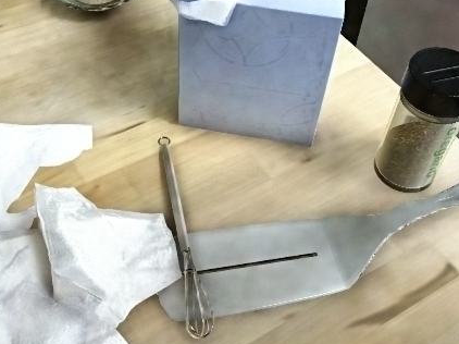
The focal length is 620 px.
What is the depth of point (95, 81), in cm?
55.0
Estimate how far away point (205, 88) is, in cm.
48.0
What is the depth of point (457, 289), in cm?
42.6
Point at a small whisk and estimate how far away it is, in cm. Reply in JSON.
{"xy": [182, 226], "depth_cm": 44.0}
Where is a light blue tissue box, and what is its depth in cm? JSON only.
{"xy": [218, 91], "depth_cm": 48.0}
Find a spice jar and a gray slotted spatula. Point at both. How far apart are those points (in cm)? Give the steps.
Spice jar: at (418, 134), depth: about 43.0 cm
Gray slotted spatula: at (231, 293), depth: about 41.6 cm
Offset in the image plane: about 16.7 cm
Depth offset = 43.0 - 41.6 = 1.4 cm
Distance = sqrt(offset in the image plane^2 + depth offset^2) = sqrt(16.7^2 + 1.4^2) = 16.8 cm
